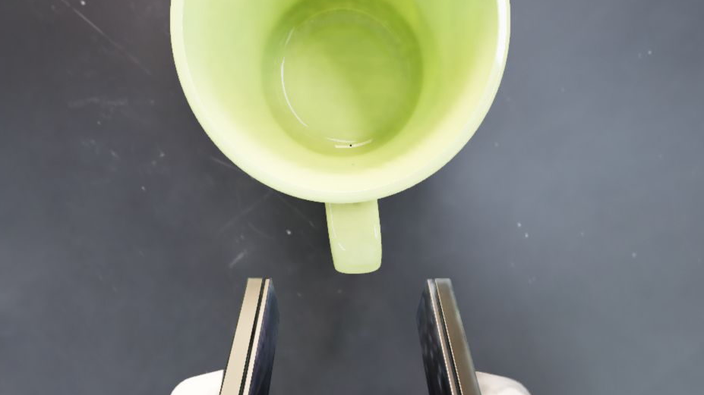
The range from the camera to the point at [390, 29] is 17.1 cm.
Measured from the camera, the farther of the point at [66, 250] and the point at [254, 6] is the point at [66, 250].
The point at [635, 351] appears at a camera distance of 22.1 cm.
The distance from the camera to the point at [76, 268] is 20.3 cm.
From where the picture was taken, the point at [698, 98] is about 19.2 cm away.
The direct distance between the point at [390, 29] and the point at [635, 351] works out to 23.5 cm.
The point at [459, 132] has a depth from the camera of 9.8 cm.
